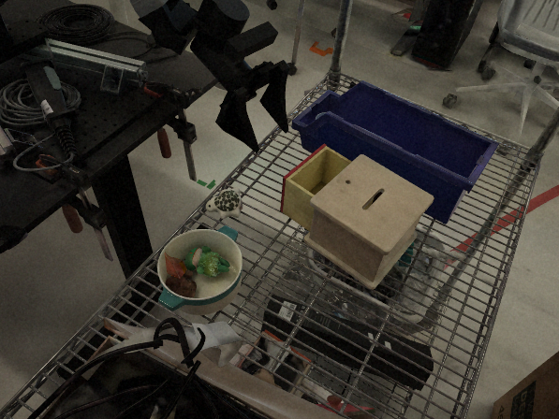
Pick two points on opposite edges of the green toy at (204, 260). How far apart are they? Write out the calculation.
Real span: about 7.2 cm
Edge pixels: (187, 254), (229, 269)
Apparent span = sqrt((229 - 187)^2 + (269 - 254)^2) = 45 px
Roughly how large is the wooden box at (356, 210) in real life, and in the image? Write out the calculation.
Real span: about 24.6 cm
Edge pixels: (295, 166), (408, 247)
Apparent span = sqrt((408 - 295)^2 + (247 - 166)^2) = 139 px
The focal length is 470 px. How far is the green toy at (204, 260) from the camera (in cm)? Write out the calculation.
Depth = focal length * real span / apparent span = 470 * 7.2 / 45 = 75.2 cm
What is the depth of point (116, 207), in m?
1.050
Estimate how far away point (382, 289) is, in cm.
130.2
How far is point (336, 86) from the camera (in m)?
1.169
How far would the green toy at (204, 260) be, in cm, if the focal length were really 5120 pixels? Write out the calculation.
Depth = focal length * real span / apparent span = 5120 * 7.2 / 45 = 819.2 cm
